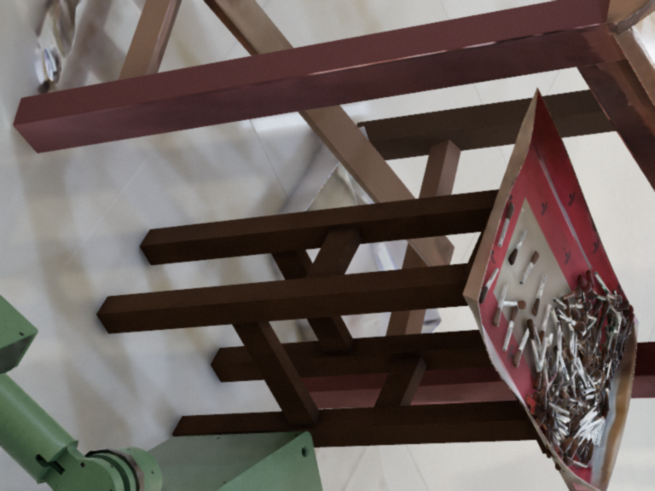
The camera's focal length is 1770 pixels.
<question>Camera distance of the wooden stool near 333,291?</question>
<answer>193 cm</answer>
<question>Find the distance between point 233,418 and the camera.</question>
<answer>218 cm</answer>
<question>Give an estimate of the distance between point 336,489 and the wooden stool near 333,291.</question>
<answer>67 cm</answer>
<question>So how far is point 589,221 from point 560,118?</question>
<answer>44 cm</answer>
<question>What is the distance between the camera and point 611,89?</question>
<answer>172 cm</answer>
<question>Estimate the camera's range to point 559,122.</question>
<answer>249 cm</answer>
<question>So how far away from us is point 242,260 in this picture?</question>
<answer>238 cm</answer>
<question>How far off is point 589,221 from whoever took this picture?</question>
<answer>207 cm</answer>
